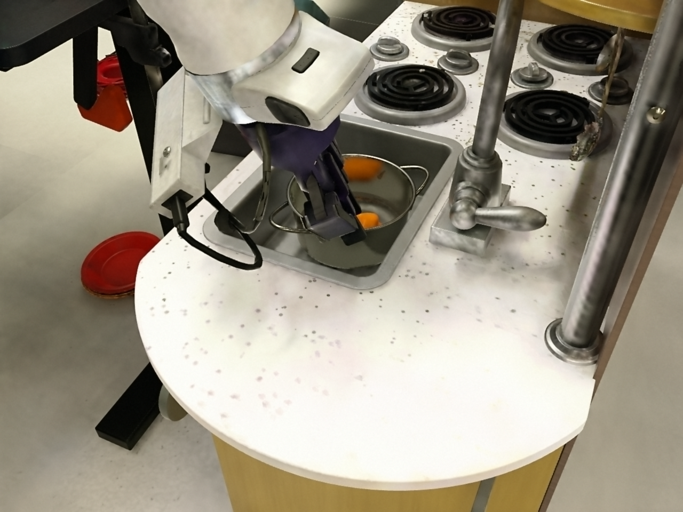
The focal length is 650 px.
How far apart are the spot at (x=34, y=138) and the spot at (x=626, y=145) in real space, point to point? [cm] -> Close to 175.9cm.
Less than 20cm between the lens and the tap lever near (x=465, y=213)? True or false? -> False
distance camera the tap spout near (x=510, y=10)
[cm] -> Estimated at 49.2cm.
Find the distance between the tap spout near (x=510, y=10) and the hob knob near (x=531, y=69). [cm] -> 32.4cm or so.
Please report how much more distance separates the camera from the hob knob near (x=531, y=69) than from the hanging utensil near (x=581, y=150). [cm] -> Just about 22.0cm.
Is the spot at (x=263, y=367) nearer than 100cm to the camera or not? True or false? -> True
Work out how far the spot at (x=626, y=145) is from the camera's viewpoint. [cm] -> It's roughly 37.5cm from the lens.
